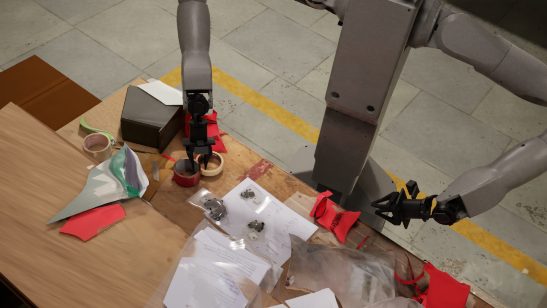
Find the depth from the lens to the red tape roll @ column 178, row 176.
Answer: That's 1.86 metres.
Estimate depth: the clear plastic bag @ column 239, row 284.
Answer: Somewhere near 1.49 metres.
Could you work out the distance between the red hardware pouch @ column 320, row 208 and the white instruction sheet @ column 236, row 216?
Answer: 0.27 metres or so.
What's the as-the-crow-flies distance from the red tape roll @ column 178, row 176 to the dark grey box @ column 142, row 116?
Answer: Roughly 0.25 metres.
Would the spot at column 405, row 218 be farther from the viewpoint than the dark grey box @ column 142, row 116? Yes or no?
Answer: no
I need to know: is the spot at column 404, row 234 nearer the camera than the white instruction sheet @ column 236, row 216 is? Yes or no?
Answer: no
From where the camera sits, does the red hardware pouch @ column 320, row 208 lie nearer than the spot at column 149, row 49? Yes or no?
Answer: yes
